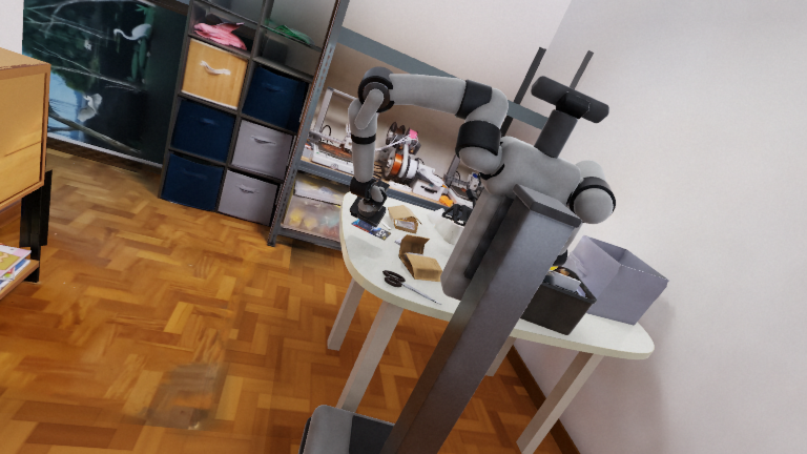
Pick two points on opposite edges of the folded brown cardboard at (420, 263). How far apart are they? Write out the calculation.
Real span ≈ 17.6 cm
Edges: (408, 234), (427, 280)
Span in pixels = sqrt((427 - 408)^2 + (280 - 234)^2) = 50 px
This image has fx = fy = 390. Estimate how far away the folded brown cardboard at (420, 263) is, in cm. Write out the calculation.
Distance = focal length * real span / span in pixels = 390 * 17.6 / 50 = 137.3 cm
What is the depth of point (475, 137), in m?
0.844
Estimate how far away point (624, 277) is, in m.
1.533
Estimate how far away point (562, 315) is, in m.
1.288
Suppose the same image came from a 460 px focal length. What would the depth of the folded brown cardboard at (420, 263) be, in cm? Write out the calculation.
Distance = focal length * real span / span in pixels = 460 * 17.6 / 50 = 161.9 cm
